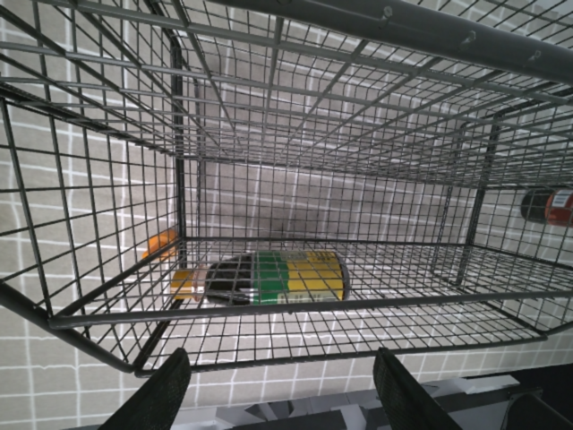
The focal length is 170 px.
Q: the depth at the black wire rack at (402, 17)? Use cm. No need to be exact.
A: Around 2 cm
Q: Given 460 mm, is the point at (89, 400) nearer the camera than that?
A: Yes
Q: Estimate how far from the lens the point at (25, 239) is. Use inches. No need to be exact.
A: Around 7 in
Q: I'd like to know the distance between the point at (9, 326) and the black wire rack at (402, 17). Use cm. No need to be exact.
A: Around 40 cm
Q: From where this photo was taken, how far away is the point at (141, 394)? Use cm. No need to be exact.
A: Around 7 cm
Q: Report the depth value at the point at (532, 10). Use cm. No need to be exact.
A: Around 23 cm
